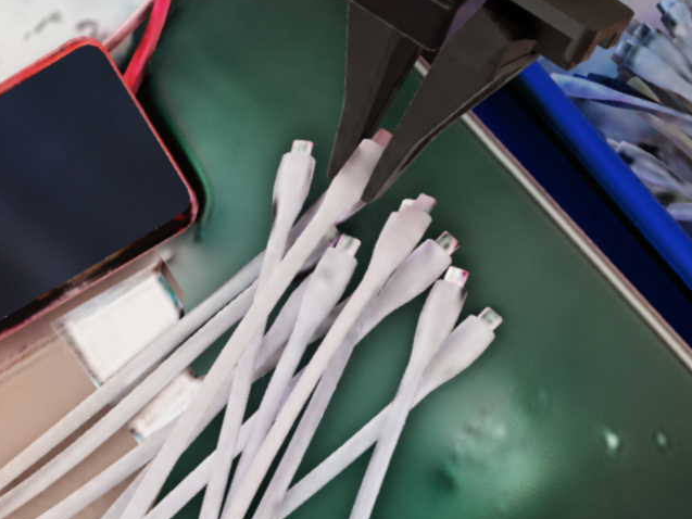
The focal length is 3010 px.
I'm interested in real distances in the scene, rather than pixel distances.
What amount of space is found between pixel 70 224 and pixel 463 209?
14.4cm

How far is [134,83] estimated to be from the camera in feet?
3.617

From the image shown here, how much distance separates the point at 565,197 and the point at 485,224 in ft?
0.834

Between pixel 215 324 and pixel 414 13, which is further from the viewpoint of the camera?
pixel 215 324

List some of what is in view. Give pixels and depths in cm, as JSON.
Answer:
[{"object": "white cable", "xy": [325, 286], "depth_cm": 107.1}, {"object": "smartphone", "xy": [77, 198], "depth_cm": 108.0}]

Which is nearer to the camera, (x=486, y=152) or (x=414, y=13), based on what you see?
(x=414, y=13)

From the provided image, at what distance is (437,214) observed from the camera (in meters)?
1.100

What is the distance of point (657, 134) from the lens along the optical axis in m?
1.416

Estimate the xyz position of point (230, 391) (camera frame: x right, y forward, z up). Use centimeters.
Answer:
(-4.1, 106.6, -4.7)

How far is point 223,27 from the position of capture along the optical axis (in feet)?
3.681

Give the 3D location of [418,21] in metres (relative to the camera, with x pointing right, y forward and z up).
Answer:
(0.023, 0.936, 0.074)

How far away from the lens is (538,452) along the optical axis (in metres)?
1.071

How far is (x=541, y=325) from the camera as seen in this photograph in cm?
108.7

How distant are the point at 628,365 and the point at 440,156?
0.104 meters

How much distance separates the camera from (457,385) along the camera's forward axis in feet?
3.536

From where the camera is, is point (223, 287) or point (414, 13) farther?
point (223, 287)

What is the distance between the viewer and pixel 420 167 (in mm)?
1106

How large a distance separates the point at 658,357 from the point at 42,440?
22.3 centimetres
